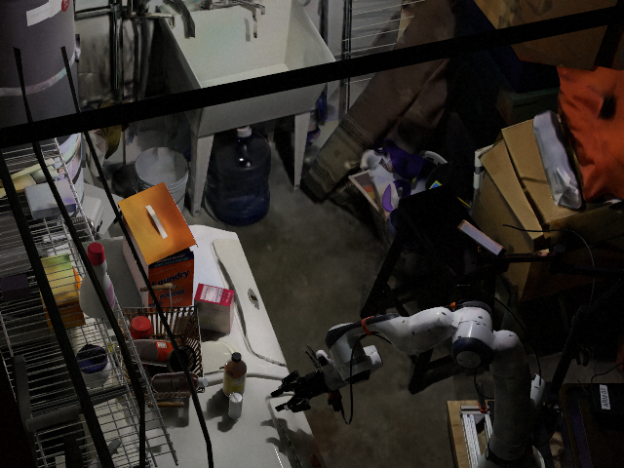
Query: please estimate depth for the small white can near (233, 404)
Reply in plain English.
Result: About 3.99 meters.
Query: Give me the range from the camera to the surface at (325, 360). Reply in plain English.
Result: It's 3.94 meters away.
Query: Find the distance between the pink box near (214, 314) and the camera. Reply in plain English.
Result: The camera is 4.20 meters from the pink box near (214, 314).
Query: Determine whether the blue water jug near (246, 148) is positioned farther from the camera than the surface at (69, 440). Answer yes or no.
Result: Yes
